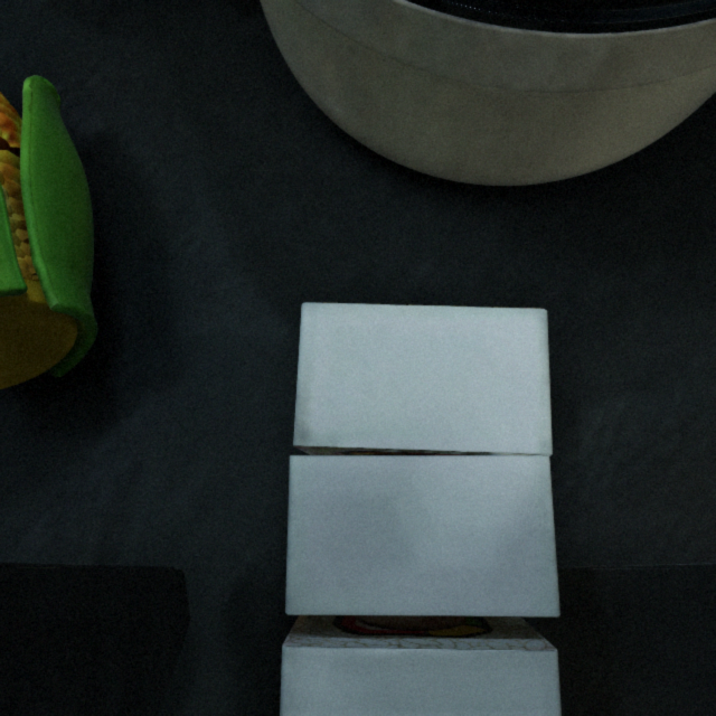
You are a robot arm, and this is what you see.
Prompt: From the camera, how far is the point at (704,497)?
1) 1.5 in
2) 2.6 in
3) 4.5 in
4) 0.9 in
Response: 3

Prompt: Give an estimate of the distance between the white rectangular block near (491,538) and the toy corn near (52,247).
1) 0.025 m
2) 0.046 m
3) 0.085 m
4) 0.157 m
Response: 3

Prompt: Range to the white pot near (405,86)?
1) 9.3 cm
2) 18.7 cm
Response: 1

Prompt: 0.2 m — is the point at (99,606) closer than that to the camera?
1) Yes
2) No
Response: 1

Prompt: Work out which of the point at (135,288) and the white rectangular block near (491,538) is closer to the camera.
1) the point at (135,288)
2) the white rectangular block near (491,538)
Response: 2

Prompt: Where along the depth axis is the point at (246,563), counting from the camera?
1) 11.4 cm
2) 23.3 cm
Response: 1

